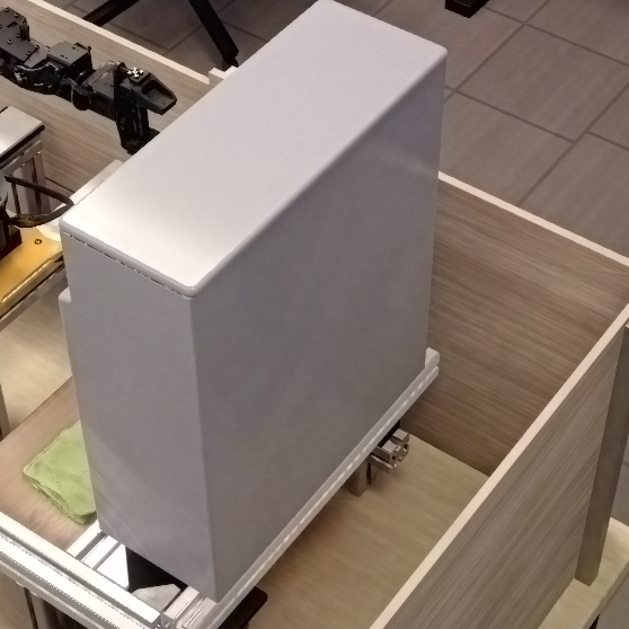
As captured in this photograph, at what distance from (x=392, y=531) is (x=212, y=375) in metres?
0.56

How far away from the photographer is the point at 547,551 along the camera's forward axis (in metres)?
1.63

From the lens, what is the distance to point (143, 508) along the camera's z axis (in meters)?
1.54

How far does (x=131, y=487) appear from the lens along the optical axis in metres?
1.53

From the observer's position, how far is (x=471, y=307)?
1.72 metres

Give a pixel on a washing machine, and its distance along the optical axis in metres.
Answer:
[265, 293], 1.362 metres

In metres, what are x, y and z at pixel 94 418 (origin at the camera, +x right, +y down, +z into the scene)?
(-0.205, 0.097, 1.485)

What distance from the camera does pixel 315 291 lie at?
1.45m

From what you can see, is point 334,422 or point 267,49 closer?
point 267,49

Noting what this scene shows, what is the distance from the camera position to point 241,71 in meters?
1.44

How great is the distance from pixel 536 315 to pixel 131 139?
0.47m

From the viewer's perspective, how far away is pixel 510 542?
4.871 ft

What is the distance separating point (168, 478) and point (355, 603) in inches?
15.55

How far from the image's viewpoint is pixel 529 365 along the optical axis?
172.2cm

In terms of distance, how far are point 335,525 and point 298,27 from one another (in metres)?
0.63

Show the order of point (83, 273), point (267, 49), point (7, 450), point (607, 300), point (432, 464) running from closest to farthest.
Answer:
point (83, 273) → point (267, 49) → point (607, 300) → point (7, 450) → point (432, 464)

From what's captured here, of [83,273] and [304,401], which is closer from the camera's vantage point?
[83,273]

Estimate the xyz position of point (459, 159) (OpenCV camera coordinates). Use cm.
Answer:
(30.9, -33.0, 338.7)
